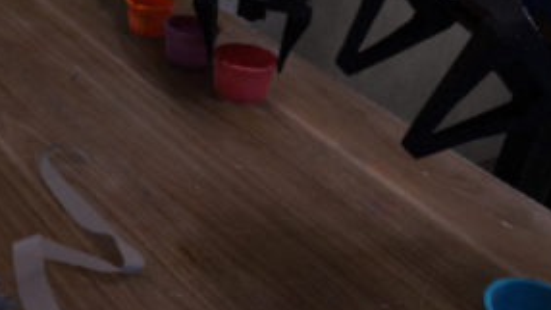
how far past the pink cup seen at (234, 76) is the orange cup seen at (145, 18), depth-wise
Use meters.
0.116
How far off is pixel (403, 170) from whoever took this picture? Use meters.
0.712
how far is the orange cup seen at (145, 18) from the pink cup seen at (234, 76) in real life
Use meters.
0.178
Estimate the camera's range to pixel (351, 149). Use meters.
0.732
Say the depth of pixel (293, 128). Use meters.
0.751
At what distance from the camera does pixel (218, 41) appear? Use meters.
0.919
